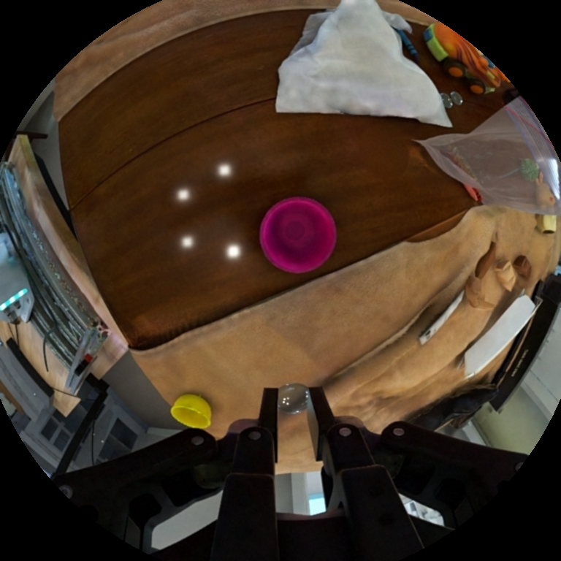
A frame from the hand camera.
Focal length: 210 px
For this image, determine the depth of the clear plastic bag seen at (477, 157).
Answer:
From the viewpoint of this photo, the clear plastic bag seen at (477, 157) is 8.7 cm away.
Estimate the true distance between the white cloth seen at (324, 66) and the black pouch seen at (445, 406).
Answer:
The Euclidean distance from the white cloth seen at (324, 66) to the black pouch seen at (445, 406) measures 54.6 cm.
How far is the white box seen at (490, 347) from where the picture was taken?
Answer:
In camera coordinates, the white box seen at (490, 347) has a depth of 19.6 cm.
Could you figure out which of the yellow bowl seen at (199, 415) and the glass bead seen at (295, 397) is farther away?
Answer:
Between the yellow bowl seen at (199, 415) and the glass bead seen at (295, 397), the object deeper in the scene is the yellow bowl.
